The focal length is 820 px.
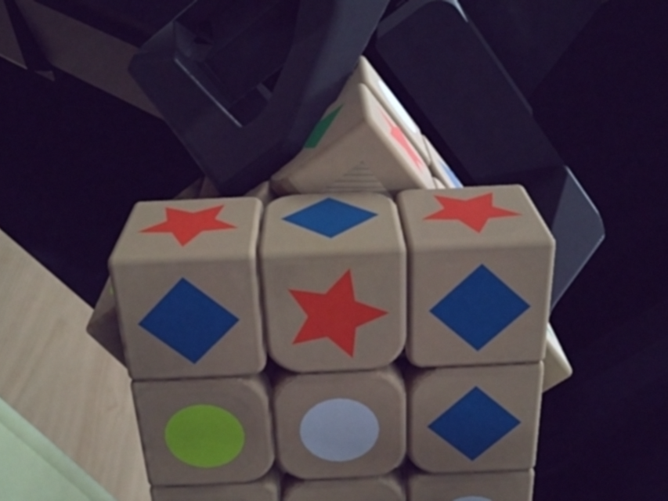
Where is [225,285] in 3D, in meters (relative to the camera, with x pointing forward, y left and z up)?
(0.104, 0.014, -0.004)

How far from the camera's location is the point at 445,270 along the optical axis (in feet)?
0.341

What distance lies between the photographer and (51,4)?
0.353 m

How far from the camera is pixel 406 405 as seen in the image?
0.376 ft

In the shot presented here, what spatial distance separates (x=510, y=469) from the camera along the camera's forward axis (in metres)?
0.119

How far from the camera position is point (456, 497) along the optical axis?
0.121 m

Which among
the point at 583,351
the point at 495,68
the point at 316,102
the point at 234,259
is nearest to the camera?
the point at 234,259

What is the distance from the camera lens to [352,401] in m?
0.113

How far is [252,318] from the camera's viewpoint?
0.107 meters

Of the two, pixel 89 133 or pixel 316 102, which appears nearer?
pixel 316 102

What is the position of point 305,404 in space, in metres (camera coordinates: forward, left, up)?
(0.113, 0.004, -0.021)

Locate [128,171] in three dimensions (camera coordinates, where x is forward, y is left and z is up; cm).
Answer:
(163.1, 40.9, 15.6)

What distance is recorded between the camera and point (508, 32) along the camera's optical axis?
0.212 m

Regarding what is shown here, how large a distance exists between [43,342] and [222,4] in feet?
1.447

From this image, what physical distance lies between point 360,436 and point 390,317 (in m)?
0.020

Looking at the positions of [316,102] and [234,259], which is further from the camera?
[316,102]

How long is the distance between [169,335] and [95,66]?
28.9cm

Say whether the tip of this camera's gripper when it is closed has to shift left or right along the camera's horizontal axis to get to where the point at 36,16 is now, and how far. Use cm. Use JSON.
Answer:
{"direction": "left", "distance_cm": 13.1}

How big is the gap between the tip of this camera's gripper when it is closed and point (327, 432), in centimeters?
1.6

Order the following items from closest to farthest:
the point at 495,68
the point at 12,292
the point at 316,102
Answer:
the point at 316,102
the point at 495,68
the point at 12,292

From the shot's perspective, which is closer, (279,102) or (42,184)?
(279,102)

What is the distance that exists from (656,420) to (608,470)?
0.452ft

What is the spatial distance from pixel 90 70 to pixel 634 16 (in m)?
1.314

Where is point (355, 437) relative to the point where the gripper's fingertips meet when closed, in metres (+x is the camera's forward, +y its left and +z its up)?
(0.010, -0.004, 0.012)

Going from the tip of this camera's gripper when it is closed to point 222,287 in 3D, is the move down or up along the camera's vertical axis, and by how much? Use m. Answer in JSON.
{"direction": "up", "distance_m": 0.033}

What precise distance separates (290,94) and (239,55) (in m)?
0.049

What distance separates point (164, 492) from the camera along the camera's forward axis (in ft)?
0.393
